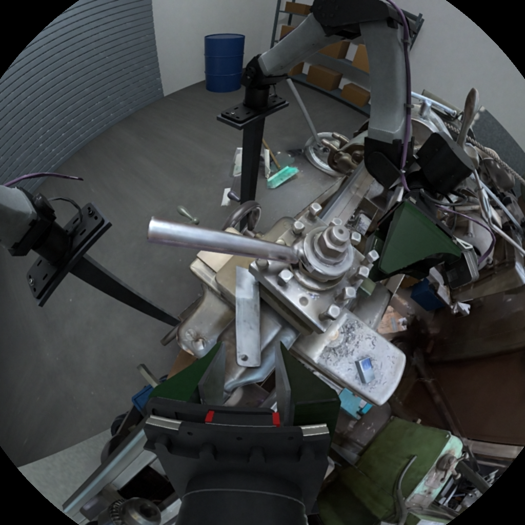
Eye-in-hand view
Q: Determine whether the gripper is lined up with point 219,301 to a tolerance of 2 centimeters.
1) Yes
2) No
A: 2
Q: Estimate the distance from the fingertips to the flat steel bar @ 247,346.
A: 2.1 centimeters
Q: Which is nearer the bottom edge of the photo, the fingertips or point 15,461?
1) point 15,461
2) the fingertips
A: 1
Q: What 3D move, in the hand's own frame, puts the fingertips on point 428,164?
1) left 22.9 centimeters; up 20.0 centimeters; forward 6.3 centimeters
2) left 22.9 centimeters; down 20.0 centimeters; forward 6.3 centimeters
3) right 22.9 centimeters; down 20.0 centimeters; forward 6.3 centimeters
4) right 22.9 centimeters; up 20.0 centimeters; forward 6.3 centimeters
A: 4
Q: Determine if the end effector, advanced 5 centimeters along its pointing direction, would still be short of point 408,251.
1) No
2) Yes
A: 1
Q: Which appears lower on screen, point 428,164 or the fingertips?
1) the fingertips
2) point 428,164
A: 1
